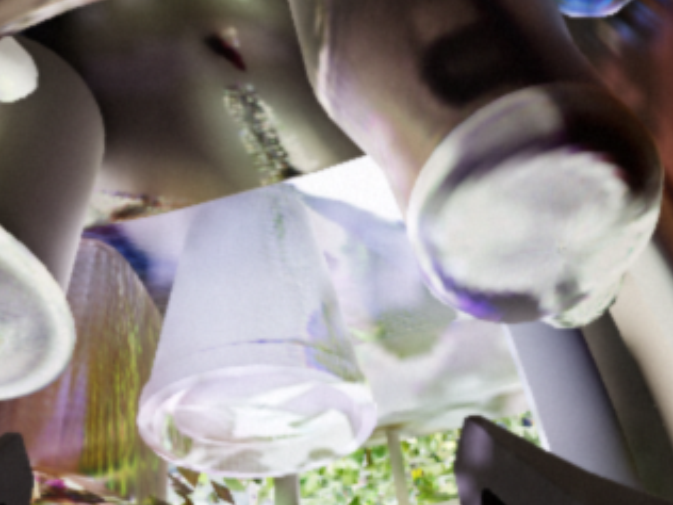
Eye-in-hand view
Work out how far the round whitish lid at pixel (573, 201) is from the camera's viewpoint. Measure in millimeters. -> About 149 mm.
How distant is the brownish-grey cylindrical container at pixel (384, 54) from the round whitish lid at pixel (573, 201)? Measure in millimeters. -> About 82 mm.
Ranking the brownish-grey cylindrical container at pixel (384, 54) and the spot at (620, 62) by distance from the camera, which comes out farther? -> The spot at (620, 62).
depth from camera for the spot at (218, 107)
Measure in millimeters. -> About 407 mm.
